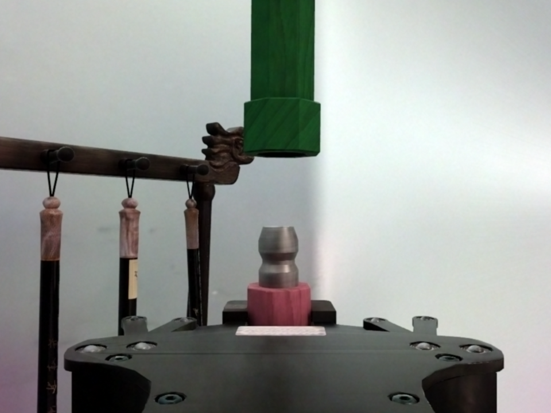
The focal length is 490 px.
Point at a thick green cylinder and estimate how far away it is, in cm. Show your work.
Pixel: (287, 92)
Edges: (250, 79), (314, 79)
Size in pixels = 314 - 250 = 64 px
Real size: about 2.0 cm
Depth = focal length * real size / size in pixels = 490 * 2.0 / 64 = 15.3 cm
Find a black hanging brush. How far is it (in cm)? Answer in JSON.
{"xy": [130, 295], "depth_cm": 24.5}
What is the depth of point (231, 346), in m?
0.10
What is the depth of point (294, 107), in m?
0.15
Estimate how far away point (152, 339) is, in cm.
10.9
